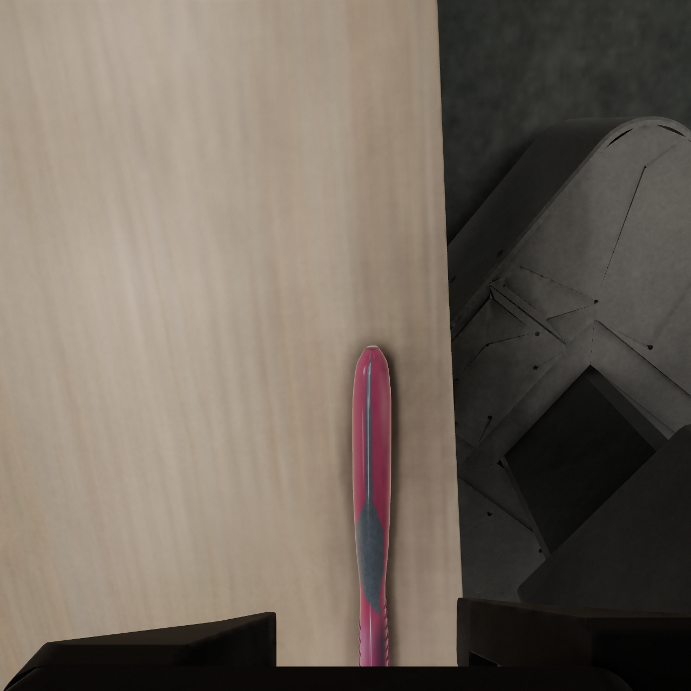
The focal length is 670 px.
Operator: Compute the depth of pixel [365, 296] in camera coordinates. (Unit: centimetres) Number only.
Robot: 17.0
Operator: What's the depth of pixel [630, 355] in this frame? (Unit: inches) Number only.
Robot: 23.0
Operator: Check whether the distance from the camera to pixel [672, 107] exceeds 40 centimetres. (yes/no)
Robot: Yes.
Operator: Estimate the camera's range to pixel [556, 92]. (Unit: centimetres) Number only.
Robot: 74.5
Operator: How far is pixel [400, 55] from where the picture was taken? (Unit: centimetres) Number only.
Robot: 15.3
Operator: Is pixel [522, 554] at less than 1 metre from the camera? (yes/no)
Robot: Yes.
